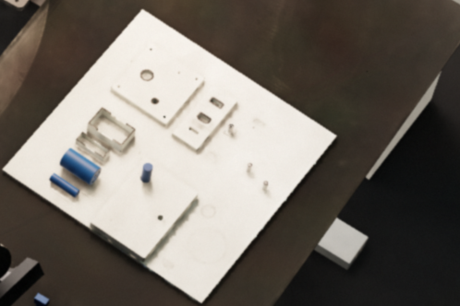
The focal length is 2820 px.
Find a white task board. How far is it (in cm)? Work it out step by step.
Location: (218, 123)
Opposite edges: (73, 89), (268, 220)
Size in the image = √((268 - 73)² + (220 - 89)²) = 235 px
Real size ≈ 38.3 cm
Distance = focal length · real size / size in the image = 2820 · 38.3 / 235 = 459.6 cm
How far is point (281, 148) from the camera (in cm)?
450.9
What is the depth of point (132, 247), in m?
4.39
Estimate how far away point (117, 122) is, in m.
4.48
